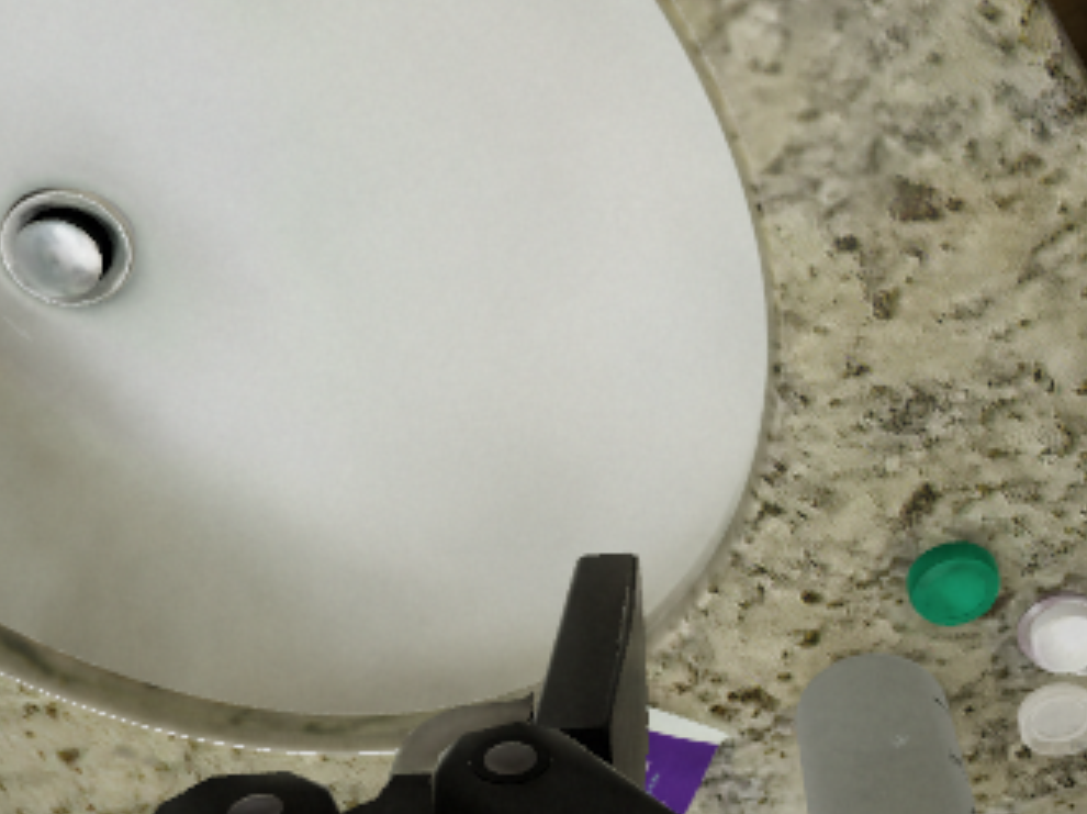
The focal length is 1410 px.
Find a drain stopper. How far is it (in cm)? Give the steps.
Pixel: (54, 255)
Edges: (13, 257), (101, 257)
Span in the image = 101 − 13 = 88 px
True span ≈ 3.6 cm
Depth = focal length × true span ÷ span in the image = 1410 × 3.6 ÷ 88 = 57.7 cm
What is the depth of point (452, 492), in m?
0.617
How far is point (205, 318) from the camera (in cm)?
62.1
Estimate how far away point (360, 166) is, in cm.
57.2
